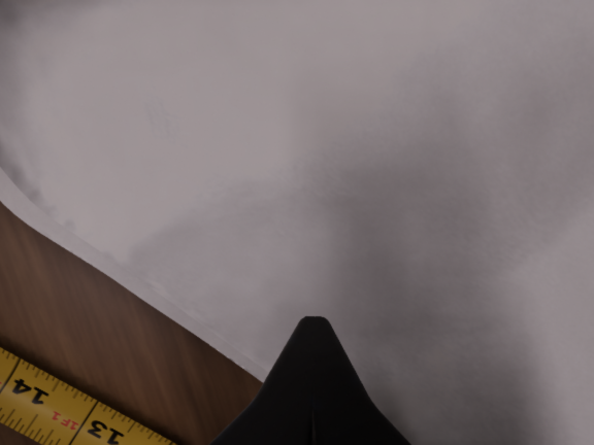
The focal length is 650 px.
Question: Give the 3D distance separating the spot at pixel [467, 93] and the spot at pixel [30, 412].
Answer: 16.2 cm

Question: what depth is the spot at pixel [467, 93] at
Answer: 19.6 cm

Question: i need the depth for the spot at pixel [515, 351]
Answer: 20.8 cm

Question: Please report the distance between the lens and the spot at pixel [547, 93].
Answer: 19.3 cm

Question: Q: distance between the spot at pixel [439, 296] and the spot at pixel [515, 351]?
Answer: 3.2 cm

Question: For the log: distance between the spot at pixel [225, 149] and the spot at pixel [490, 235]?
Answer: 8.7 cm

